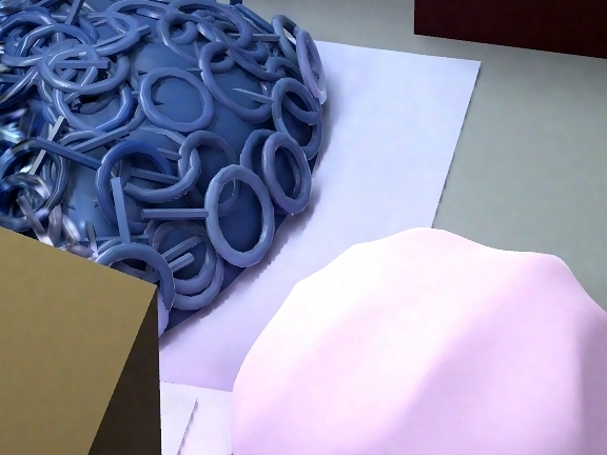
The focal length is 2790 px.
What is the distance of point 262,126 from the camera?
7.933 feet

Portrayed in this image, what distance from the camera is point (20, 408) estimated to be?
175.1 cm

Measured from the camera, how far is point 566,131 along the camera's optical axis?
2.50m

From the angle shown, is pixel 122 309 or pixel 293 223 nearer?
pixel 122 309

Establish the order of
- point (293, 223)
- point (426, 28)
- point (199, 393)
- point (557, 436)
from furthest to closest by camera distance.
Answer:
point (426, 28) > point (293, 223) > point (199, 393) > point (557, 436)

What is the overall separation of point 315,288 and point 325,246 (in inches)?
7.82

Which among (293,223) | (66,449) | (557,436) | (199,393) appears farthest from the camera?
(293,223)

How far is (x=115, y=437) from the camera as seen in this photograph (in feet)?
5.85

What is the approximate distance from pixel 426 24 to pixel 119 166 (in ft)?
1.40

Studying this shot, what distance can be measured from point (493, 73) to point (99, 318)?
2.754ft

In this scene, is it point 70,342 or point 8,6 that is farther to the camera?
point 8,6

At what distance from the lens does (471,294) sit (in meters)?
2.15

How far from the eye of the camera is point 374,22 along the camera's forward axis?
2.63 m

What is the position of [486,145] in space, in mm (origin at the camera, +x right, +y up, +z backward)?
(163, 73, -2486)

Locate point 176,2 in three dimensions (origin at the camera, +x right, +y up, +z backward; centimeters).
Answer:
(-11.4, 20.1, -249.0)

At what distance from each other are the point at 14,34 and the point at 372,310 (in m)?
0.46

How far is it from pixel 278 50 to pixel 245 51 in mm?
67

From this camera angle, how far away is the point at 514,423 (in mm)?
2094

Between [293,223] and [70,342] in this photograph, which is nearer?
[70,342]

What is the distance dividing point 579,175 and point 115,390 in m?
0.79

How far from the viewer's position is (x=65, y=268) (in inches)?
73.00

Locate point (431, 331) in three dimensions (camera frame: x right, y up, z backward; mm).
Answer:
(97, -79, -2120)

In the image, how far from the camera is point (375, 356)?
2121 millimetres
